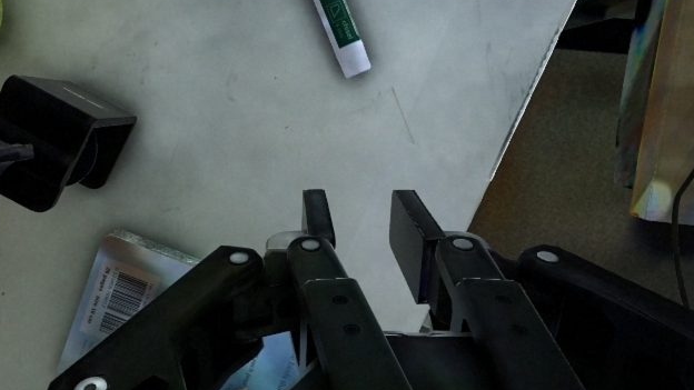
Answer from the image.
(1) Compare the black clamp at pixel 41,141 with the green marker at pixel 349,46: which one is closer to the camera?
Solution: the black clamp
(2) how far away is the green marker at pixel 349,46 from the black clamp at pixel 41,141
Solution: 7 inches
(3) Range to the point at 127,138?
Solution: 11 inches
(4) camera to the point at 71,67 distance pls
Solution: 11 inches
(5) Along the viewing direction, how far away is the point at 653,129?
Solution: 23 inches
